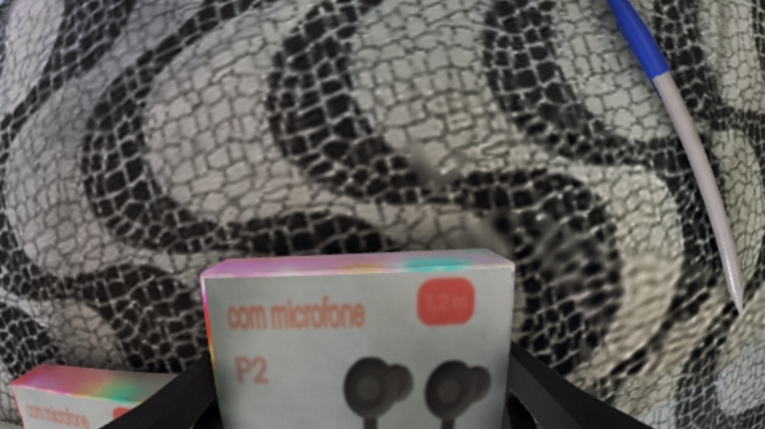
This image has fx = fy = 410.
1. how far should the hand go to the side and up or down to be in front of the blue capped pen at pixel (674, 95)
112 mm to the right; 76 mm up
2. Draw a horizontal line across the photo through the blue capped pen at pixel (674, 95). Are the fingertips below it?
yes
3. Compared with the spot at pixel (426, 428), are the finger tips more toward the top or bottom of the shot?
top
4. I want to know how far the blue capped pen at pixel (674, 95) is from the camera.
108 mm
